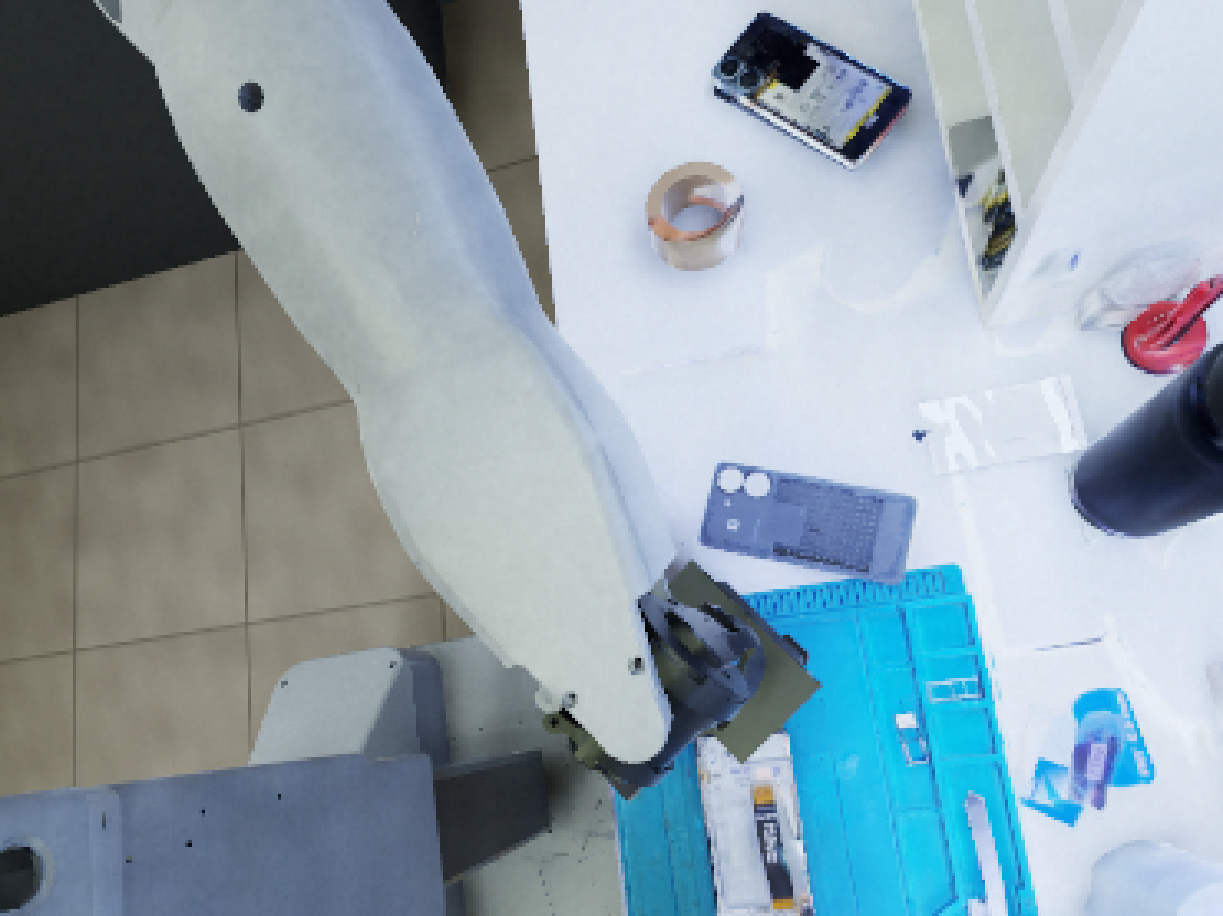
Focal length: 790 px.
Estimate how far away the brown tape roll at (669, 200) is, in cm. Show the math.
Actual span ≈ 8.6 cm
Opposite edges: (645, 216), (746, 216)
Span in the image = 746 - 645 = 101 px
Depth = focal length × actual span / span in the image = 790 × 8.6 / 101 = 67.3 cm
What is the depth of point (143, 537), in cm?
173.3
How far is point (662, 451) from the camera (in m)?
0.69
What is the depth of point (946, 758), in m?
0.59
